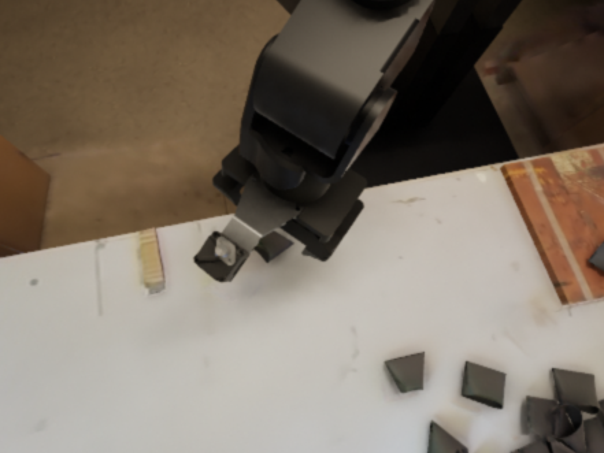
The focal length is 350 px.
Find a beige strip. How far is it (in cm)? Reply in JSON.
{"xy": [149, 251], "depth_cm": 41.1}
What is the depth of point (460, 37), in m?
0.776
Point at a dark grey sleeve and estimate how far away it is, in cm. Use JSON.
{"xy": [451, 449], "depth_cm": 33.7}
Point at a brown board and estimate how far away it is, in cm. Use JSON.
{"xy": [578, 215], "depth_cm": 42.6}
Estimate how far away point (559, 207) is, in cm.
43.0
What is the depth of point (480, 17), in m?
0.716
